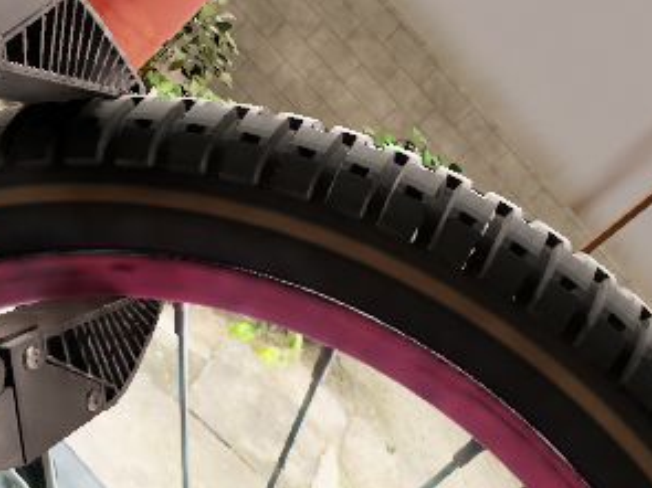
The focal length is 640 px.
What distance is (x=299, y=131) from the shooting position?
6.12 inches

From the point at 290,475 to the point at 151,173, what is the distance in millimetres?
1894

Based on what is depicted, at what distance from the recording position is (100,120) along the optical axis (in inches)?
6.30

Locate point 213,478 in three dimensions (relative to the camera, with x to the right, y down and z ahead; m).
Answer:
(-0.278, 0.590, 1.625)

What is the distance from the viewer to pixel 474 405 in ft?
0.504

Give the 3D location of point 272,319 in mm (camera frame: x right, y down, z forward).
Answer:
(-13, 19, 163)

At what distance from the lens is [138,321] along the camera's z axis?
177 mm

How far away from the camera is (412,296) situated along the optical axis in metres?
0.145

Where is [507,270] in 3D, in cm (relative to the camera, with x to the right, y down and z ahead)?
(4.0, 0.6, 14.0)

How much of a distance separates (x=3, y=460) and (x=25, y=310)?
4.9 cm

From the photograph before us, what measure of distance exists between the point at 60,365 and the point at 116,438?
4.851 ft

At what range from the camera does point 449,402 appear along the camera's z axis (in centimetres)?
15.5

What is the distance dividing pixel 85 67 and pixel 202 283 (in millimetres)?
58

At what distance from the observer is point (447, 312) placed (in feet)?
0.472

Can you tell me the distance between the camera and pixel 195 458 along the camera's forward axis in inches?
64.28

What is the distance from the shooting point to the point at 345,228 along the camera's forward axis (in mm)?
146
